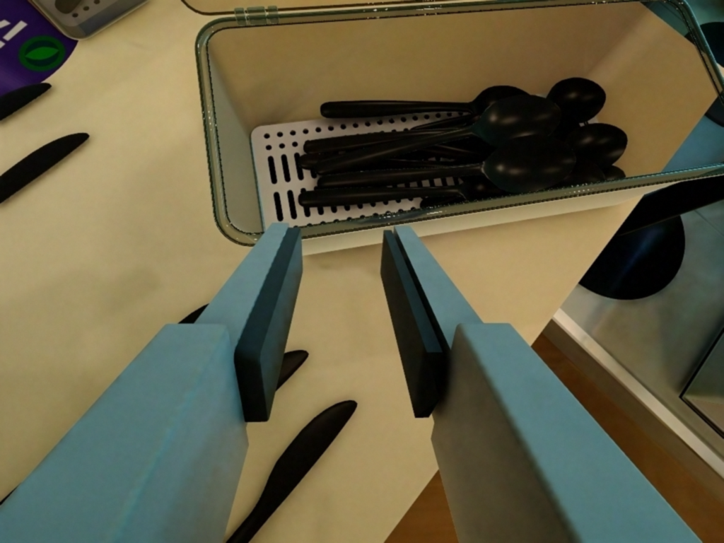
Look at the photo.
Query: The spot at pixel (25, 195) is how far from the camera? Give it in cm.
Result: 18
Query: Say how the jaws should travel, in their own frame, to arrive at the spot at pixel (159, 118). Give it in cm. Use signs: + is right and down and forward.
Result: (-12, -3, 16)
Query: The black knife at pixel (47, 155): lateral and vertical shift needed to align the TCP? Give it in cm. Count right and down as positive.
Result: (-17, -1)
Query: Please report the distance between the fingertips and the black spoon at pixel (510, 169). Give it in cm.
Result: 15
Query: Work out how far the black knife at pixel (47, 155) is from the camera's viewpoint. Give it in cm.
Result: 19
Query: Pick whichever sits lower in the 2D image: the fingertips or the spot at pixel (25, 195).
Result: the fingertips
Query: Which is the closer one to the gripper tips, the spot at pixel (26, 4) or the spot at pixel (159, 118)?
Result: spot at pixel (159, 118)
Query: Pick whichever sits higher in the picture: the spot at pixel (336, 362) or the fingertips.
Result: the fingertips
